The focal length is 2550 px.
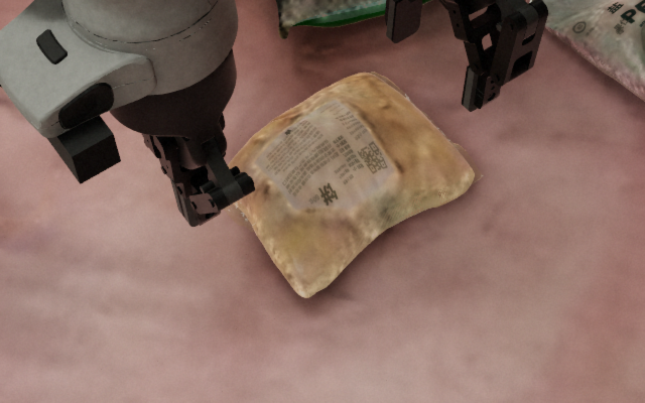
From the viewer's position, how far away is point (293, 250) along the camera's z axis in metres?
1.509

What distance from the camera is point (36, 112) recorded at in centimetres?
130.7

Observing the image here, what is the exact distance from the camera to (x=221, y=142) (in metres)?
1.389

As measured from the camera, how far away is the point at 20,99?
131.4cm

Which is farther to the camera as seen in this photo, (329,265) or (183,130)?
(329,265)

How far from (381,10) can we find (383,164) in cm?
13.6

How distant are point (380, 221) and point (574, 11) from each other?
211 millimetres

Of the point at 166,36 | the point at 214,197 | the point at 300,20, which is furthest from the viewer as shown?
the point at 300,20

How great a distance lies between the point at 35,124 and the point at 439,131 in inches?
13.32

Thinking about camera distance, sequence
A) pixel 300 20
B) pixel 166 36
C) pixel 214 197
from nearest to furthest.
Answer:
pixel 166 36, pixel 214 197, pixel 300 20

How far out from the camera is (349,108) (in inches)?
61.22

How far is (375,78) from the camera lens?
5.230 feet

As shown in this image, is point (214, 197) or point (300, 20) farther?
point (300, 20)

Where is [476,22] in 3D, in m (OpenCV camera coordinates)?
(0.091, -0.106, 1.505)

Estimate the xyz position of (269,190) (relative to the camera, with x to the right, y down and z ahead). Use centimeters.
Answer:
(-3.2, -0.6, 153.0)

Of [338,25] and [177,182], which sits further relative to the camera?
[338,25]

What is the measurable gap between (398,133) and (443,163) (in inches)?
1.31

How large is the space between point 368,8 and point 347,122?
0.112 metres

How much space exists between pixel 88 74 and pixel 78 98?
1.3 cm

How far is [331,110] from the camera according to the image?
1.555 meters

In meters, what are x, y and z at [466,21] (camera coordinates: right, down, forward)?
(0.084, -0.105, 1.492)

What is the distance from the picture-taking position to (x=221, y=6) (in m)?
1.312

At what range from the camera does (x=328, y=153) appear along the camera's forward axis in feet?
5.033
